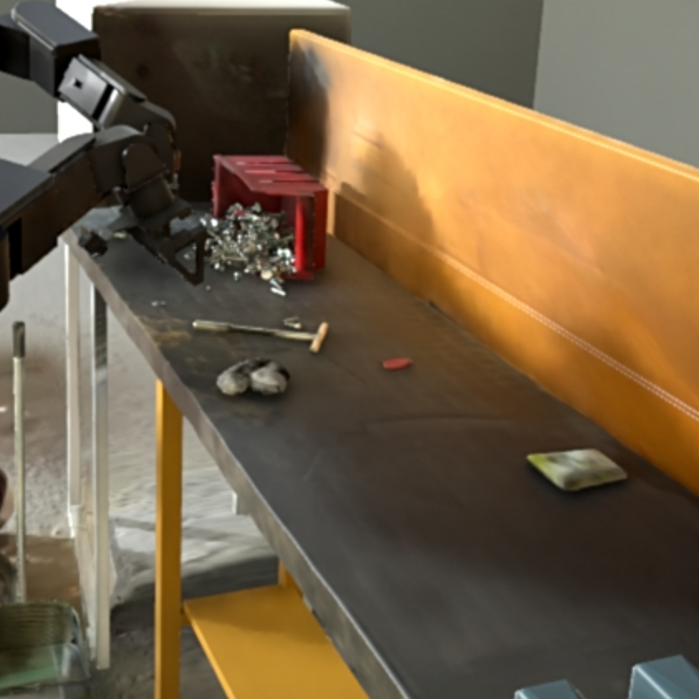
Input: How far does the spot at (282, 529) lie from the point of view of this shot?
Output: 1.19 metres
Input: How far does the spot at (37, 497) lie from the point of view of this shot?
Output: 3.30 metres
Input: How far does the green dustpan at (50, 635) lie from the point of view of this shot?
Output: 2.69 metres
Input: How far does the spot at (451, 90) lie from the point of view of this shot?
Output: 1.70 metres
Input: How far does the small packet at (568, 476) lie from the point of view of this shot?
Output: 1.29 metres
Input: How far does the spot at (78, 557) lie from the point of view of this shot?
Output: 2.97 metres
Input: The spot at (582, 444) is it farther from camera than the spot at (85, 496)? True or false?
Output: false
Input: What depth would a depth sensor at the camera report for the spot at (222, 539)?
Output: 3.15 metres
